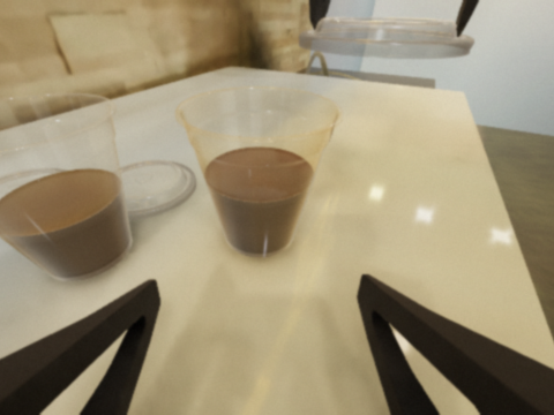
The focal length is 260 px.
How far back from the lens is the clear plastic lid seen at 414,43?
approx. 0.118 m
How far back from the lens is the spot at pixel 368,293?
approx. 0.105 m
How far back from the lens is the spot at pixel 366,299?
approx. 0.107 m
